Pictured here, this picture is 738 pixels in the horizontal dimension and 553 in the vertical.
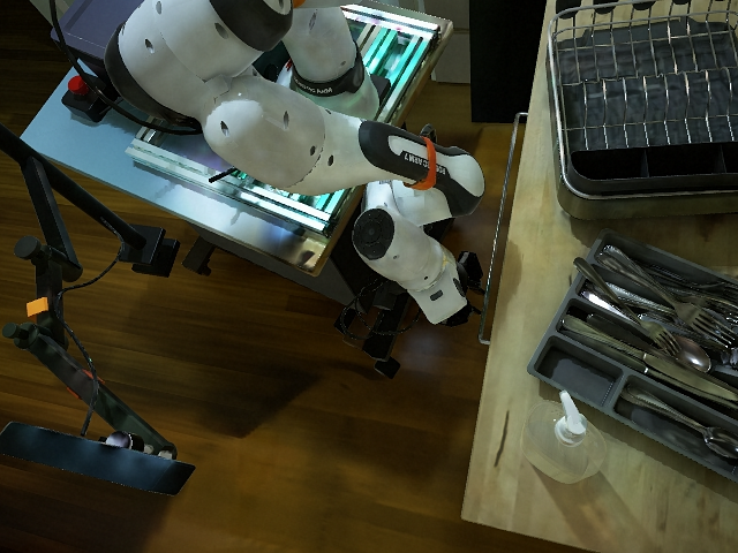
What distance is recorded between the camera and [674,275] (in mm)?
903

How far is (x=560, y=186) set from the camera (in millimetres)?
901

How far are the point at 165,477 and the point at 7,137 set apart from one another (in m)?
0.614

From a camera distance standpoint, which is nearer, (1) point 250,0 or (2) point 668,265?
(1) point 250,0

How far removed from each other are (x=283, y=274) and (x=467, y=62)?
0.985 meters

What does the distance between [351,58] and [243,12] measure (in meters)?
0.494

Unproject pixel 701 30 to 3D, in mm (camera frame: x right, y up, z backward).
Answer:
(573, 424, -1044)

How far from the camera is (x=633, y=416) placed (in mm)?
853

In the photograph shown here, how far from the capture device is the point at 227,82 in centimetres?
62.1

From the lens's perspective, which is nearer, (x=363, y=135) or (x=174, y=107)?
(x=174, y=107)

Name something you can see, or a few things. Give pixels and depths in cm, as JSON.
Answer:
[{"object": "teaspoon", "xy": [723, 446], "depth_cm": 81.0}, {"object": "knife", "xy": [633, 361], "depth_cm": 85.9}, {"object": "gray dish rack", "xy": [615, 86], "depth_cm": 104.6}, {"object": "metal fork", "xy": [580, 266], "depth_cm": 90.0}, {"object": "clear pump bottle", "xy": [546, 451], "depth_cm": 69.8}]

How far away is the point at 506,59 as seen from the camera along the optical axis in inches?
76.33

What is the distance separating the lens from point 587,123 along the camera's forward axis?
1.032m

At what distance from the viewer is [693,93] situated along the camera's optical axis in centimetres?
100.8

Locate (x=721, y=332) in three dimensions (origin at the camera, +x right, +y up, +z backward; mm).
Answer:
(490, -78, -843)

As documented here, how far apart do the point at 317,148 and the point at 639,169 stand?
1.597ft

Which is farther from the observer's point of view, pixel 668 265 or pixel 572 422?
pixel 668 265

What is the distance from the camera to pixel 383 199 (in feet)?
2.832
